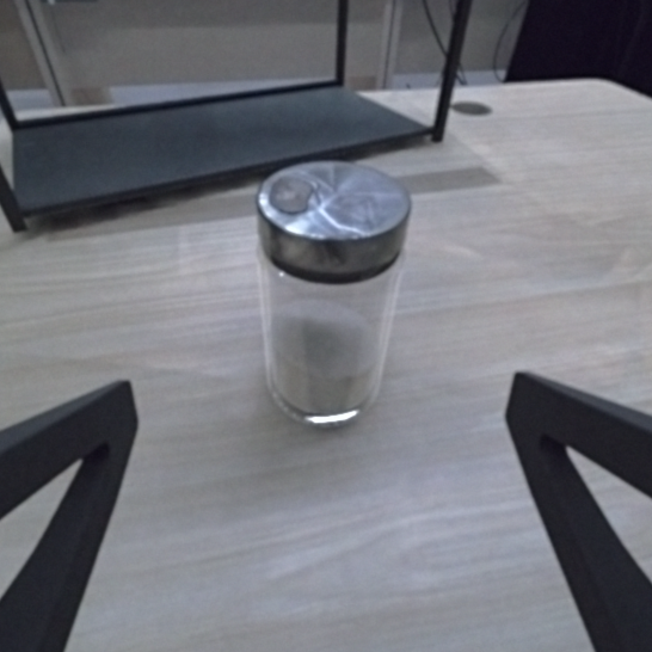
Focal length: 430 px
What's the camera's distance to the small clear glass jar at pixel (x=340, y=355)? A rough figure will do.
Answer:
Measured from the camera, the small clear glass jar at pixel (x=340, y=355) is 0.17 m away.
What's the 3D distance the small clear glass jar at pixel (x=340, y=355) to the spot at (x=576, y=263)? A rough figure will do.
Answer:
Measured in 3D, the distance from the small clear glass jar at pixel (x=340, y=355) to the spot at (x=576, y=263) is 0.22 m.
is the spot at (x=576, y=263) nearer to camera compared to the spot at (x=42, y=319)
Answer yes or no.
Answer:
no
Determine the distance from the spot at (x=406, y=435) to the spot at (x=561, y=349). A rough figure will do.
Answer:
The real-world distance between the spot at (x=406, y=435) and the spot at (x=561, y=349) is approximately 0.11 m.
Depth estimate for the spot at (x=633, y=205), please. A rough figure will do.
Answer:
The estimated depth of the spot at (x=633, y=205) from the camera is 0.36 m.
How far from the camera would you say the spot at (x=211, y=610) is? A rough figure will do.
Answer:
The distance between the lens and the spot at (x=211, y=610) is 0.16 m.
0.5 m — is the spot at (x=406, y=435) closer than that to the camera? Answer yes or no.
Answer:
yes
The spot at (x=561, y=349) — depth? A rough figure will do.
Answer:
From the viewpoint of this photo, the spot at (x=561, y=349) is 0.25 m away.
